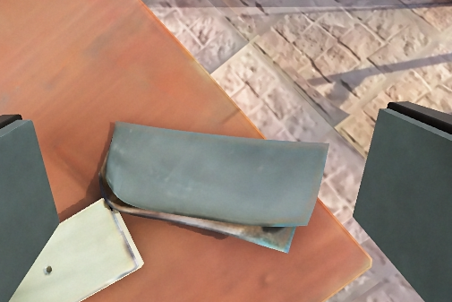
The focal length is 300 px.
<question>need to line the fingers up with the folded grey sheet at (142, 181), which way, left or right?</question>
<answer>left</answer>
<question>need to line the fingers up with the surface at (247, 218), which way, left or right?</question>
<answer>right</answer>
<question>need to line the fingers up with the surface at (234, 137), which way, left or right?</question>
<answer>right</answer>
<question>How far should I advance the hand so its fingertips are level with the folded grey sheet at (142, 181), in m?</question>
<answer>0.086</answer>
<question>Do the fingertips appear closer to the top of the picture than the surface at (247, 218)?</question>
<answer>yes</answer>
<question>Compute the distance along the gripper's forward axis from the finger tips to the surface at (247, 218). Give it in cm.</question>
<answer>5.8</answer>
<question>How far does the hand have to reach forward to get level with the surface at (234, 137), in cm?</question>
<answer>10.2</answer>
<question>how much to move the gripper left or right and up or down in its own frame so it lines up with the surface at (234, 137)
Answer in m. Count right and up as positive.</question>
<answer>(0.024, -0.028)</answer>
